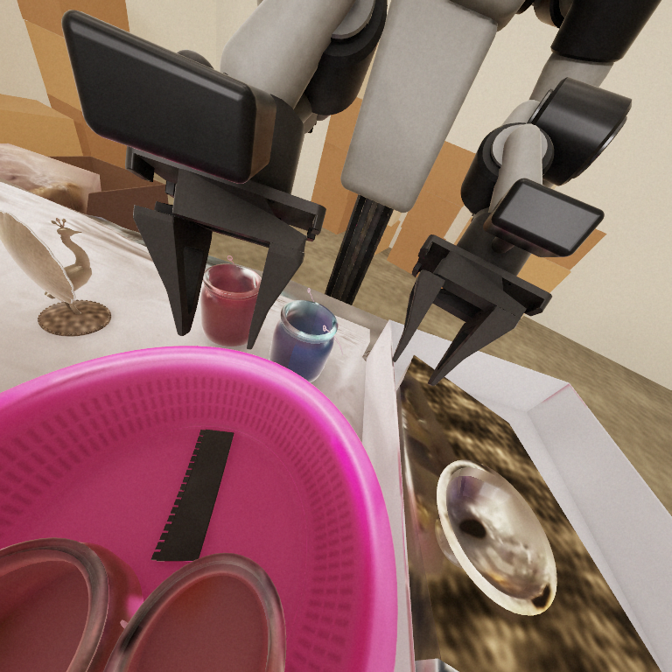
Estimate how far from the lens the black notched strip at [190, 544] is.
A) 20.4 cm
B) 38.4 cm
C) 136.9 cm
D) 72.5 cm
A) 20.4 cm
The silver oval bowl at [508, 575] vs the blue glass jar at [303, 347], which is nearer the lens?
A) the silver oval bowl
B) the blue glass jar
A) the silver oval bowl
For this image, is the peacock ornament at [88, 316] less than 70 cm away from the camera?
A) Yes
B) No
A) Yes
Less than 40 cm between the lens and point [116, 403]?
A) No
B) Yes
B) Yes
